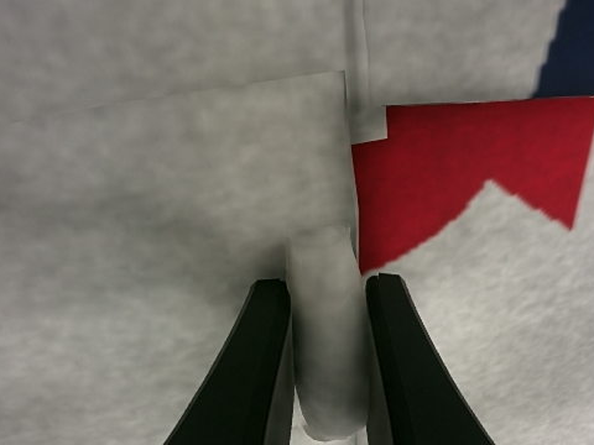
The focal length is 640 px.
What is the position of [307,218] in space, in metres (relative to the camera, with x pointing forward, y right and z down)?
(0.103, 0.002, -0.001)

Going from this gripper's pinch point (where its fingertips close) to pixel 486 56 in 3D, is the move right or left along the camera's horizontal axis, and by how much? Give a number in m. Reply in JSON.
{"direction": "right", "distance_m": 0.025}

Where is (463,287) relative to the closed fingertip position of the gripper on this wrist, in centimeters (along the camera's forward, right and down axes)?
(2.2, 3.0, -0.4)

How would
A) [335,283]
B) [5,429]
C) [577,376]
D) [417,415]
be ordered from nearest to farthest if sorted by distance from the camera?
[417,415], [335,283], [5,429], [577,376]

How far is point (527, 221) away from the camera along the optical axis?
0.13 meters

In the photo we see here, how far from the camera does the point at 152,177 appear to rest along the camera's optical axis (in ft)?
0.31

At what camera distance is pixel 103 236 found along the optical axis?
9.9cm

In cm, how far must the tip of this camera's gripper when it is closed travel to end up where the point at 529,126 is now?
5.2

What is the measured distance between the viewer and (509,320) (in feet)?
0.48

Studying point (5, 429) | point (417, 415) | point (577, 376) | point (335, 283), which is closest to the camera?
point (417, 415)

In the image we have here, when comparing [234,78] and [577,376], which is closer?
[234,78]

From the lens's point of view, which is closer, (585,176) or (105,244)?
(105,244)

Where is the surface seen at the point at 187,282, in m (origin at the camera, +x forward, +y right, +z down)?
(0.107, -0.018, 0.010)

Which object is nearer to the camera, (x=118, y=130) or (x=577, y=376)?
(x=118, y=130)

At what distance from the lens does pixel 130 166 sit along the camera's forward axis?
3.66 inches

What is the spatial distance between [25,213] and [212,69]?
0.03m

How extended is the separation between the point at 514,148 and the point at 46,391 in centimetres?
9.5

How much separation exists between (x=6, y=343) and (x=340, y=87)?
0.07m

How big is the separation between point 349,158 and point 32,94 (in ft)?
0.15

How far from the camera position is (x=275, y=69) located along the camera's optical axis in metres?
0.09

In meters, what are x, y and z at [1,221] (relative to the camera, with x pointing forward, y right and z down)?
(0.094, -0.042, 0.000)

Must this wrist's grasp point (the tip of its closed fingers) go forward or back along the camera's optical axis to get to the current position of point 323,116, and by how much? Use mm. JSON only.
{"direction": "back", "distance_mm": 20}

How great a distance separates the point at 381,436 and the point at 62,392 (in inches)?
2.36

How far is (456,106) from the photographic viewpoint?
0.11 metres

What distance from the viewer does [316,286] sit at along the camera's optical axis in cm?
9.8

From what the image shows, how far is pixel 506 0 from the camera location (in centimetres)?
9.7
